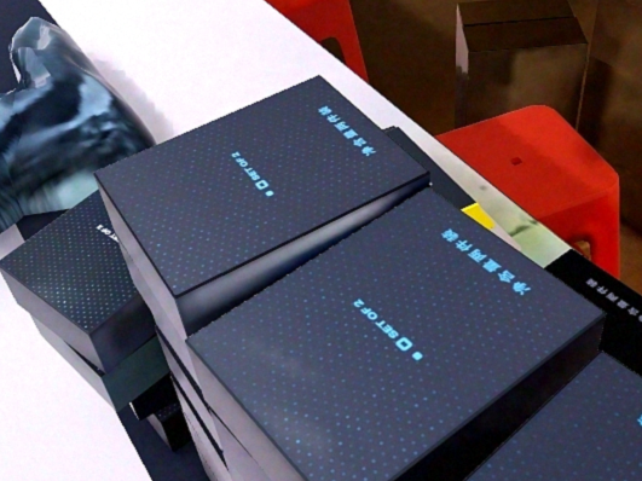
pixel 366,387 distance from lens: 15.9 inches
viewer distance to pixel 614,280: 28.0 inches
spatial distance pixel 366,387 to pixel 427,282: 2.8 inches
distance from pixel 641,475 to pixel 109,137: 32.9 inches
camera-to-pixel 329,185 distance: 20.0 inches
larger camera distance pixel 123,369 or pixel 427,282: pixel 123,369
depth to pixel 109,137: 41.7 inches
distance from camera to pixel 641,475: 14.2 inches
